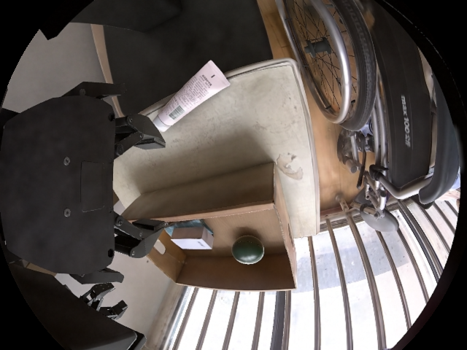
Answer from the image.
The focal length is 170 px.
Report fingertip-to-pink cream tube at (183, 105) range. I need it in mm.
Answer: 136
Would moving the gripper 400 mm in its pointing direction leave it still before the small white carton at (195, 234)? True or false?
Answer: false
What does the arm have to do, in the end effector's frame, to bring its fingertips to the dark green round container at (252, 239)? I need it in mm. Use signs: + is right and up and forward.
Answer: [103, -127, 203]
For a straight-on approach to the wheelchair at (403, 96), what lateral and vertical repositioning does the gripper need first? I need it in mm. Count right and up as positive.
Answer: [349, 133]
